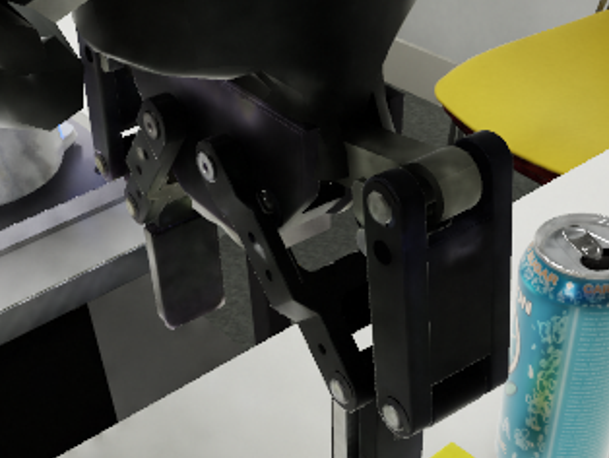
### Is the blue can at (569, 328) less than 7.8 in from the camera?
no

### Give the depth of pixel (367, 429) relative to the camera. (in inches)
approx. 8.2 in

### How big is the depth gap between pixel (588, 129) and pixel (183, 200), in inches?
approx. 43.1 in

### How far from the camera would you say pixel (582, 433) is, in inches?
approx. 19.7 in

